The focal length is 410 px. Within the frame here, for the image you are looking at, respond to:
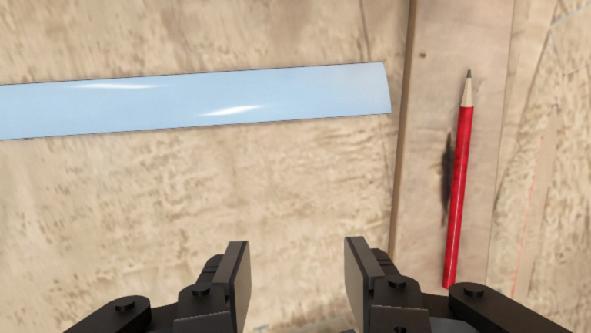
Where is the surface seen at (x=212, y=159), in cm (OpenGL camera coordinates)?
(-6.1, 0.5, -30.0)

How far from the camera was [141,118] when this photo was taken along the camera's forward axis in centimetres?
28.5

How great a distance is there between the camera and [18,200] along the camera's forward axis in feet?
1.004

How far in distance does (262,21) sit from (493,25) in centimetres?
14.9

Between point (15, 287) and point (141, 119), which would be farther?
point (15, 287)

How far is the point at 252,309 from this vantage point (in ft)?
1.109

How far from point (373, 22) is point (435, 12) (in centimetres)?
4.0

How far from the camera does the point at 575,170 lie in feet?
1.012

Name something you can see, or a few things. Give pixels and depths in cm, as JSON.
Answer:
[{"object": "red pencil", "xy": [458, 180], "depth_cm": 28.1}, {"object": "long blue strip", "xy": [72, 116], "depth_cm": 28.3}]

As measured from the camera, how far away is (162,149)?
29.7 centimetres

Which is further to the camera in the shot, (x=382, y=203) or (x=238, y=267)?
(x=382, y=203)

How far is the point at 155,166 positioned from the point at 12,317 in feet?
0.597

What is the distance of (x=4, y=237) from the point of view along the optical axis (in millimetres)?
314

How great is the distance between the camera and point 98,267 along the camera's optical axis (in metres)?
0.324

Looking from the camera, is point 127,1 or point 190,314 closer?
point 190,314

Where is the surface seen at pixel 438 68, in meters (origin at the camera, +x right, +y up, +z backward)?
(0.093, 0.064, -0.267)

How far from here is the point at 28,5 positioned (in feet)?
0.875

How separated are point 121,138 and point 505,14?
0.889ft
